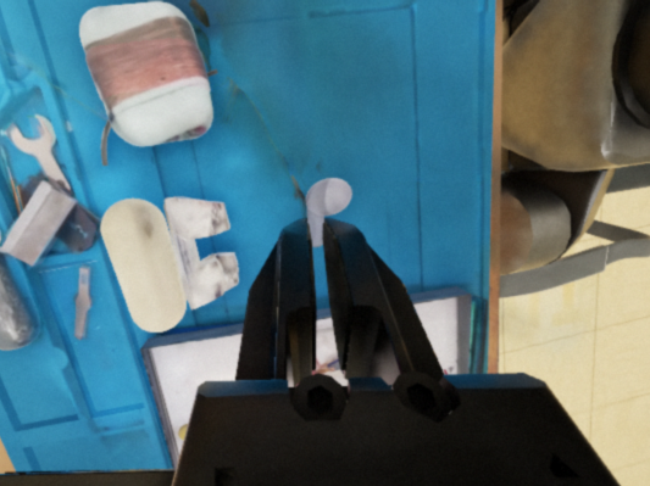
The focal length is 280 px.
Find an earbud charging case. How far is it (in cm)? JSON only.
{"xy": [128, 67], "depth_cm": 11.0}
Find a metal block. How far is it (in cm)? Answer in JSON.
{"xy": [42, 222], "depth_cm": 13.2}
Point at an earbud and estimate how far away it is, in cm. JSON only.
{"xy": [338, 196], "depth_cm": 9.3}
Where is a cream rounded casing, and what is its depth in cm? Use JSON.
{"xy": [138, 244], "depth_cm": 10.5}
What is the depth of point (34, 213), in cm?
13.1
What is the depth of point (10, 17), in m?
0.121
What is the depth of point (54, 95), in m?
0.126
